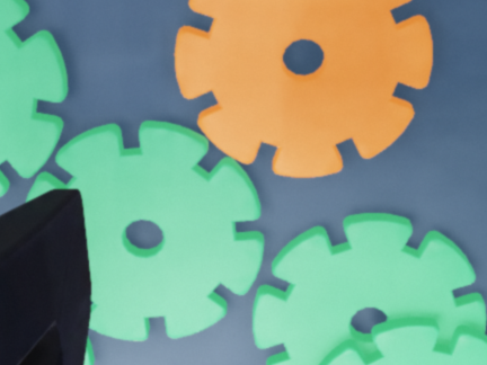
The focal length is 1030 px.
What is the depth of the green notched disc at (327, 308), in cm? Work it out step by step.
Real size ~ 3.2 cm
Edge pixels: (254, 338), (464, 253)
Size in the image = sqrt((464 - 254)**2 + (338 - 253)**2) = 227 px
Distance = focal length * real size / size in the image = 1030 * 3.2 / 227 = 14.5 cm
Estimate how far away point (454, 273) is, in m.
0.142
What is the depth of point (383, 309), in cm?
14.4
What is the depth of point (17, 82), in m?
0.132
